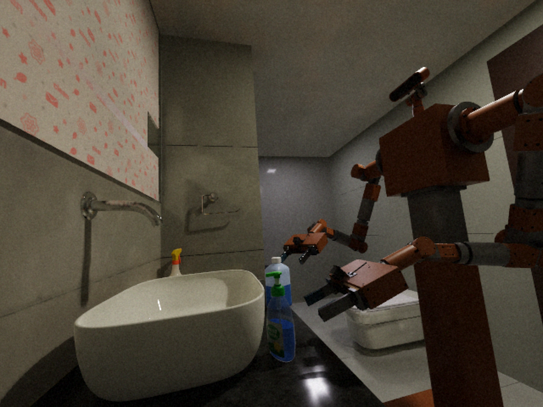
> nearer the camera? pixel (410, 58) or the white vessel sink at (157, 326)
The white vessel sink at (157, 326)
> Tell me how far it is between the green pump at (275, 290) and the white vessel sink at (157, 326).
21.6cm
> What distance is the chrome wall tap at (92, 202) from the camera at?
54.2cm
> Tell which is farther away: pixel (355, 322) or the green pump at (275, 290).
Pixel (355, 322)
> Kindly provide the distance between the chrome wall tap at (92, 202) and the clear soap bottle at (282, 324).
51.7cm
